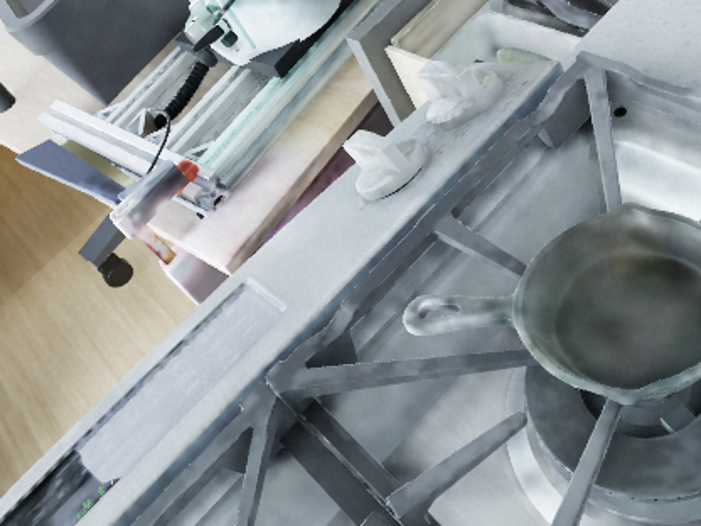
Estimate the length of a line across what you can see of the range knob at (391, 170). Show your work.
Real span ≈ 3.7 cm
Endpoints: (380, 135), (398, 190)
Apparent span = sqrt((398 - 380)^2 + (190 - 135)^2) = 58 px
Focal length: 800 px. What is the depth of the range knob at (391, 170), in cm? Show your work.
Distance = focal length * real span / apparent span = 800 * 3.7 / 58 = 51.0 cm
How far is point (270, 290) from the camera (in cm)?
51.3
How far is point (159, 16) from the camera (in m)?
1.021
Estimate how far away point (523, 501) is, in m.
0.405
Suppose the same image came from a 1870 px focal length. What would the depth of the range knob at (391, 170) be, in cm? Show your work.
Distance = focal length * real span / apparent span = 1870 * 3.7 / 58 = 119.3 cm
